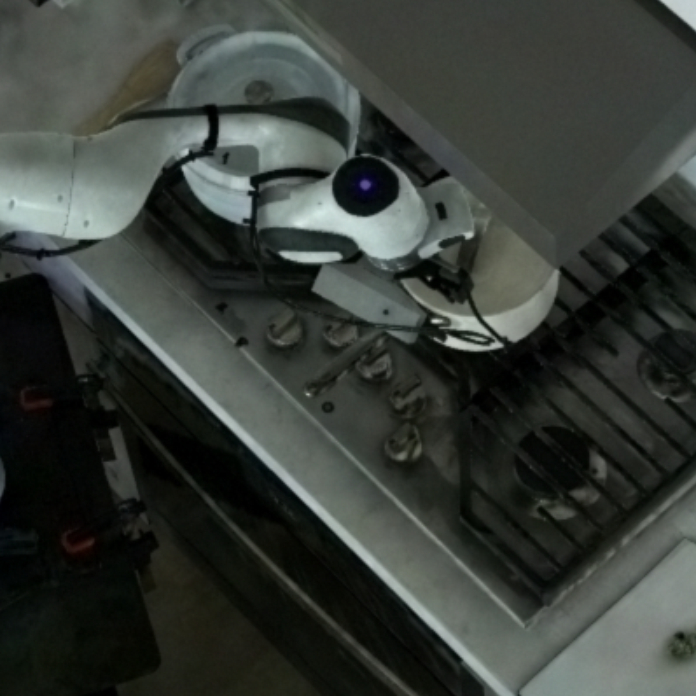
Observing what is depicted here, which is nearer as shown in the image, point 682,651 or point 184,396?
point 682,651

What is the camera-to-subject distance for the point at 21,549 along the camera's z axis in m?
3.982

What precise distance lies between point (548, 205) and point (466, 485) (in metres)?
0.812

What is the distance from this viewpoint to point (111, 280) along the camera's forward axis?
3.956 m

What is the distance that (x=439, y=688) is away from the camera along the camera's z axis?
12.842ft

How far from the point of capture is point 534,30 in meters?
3.024

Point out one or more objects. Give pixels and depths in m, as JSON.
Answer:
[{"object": "white cutting board", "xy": [693, 588], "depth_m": 3.691}, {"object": "oven door", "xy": [210, 539], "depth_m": 4.391}]

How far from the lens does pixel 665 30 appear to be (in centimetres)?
297.6

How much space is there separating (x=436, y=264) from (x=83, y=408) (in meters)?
0.713

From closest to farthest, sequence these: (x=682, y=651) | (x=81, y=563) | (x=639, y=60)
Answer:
1. (x=639, y=60)
2. (x=682, y=651)
3. (x=81, y=563)

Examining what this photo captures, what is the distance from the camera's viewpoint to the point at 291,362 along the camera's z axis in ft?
12.711

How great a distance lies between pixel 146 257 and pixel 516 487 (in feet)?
1.868

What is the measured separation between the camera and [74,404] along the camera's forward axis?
13.445 feet

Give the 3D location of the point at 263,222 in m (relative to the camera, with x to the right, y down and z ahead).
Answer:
(-0.093, -0.137, 3.419)

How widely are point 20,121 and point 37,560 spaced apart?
0.574m

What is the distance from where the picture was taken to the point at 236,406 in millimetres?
3858

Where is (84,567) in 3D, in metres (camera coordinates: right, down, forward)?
(-0.334, 0.278, 3.973)

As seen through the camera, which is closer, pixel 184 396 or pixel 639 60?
pixel 639 60
